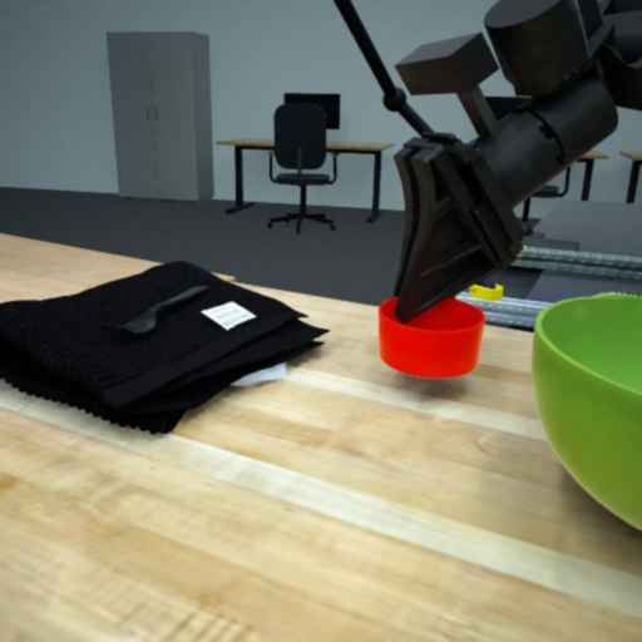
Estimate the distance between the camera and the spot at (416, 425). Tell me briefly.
Its depth is about 41.8 centimetres.
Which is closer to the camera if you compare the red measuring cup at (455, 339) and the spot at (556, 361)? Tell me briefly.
I'd say the spot at (556, 361).
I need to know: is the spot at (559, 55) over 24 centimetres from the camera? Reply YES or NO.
YES
